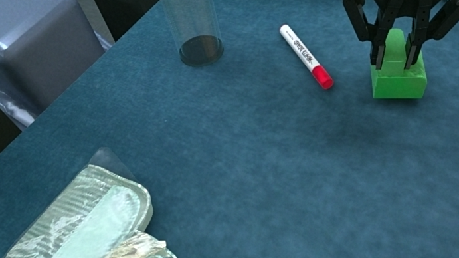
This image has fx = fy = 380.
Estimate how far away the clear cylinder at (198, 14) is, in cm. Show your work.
True size ~ 6.8 cm
Edge pixels: (168, 25), (215, 9)
Size in pixels = sqrt((215 - 168)**2 + (25 - 9)**2) = 50 px
Depth = focal length * true size / size in pixels = 380 * 6.8 / 50 = 51.7 cm
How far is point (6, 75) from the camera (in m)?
0.689
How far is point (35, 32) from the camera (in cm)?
69.1
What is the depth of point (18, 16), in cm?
69.4
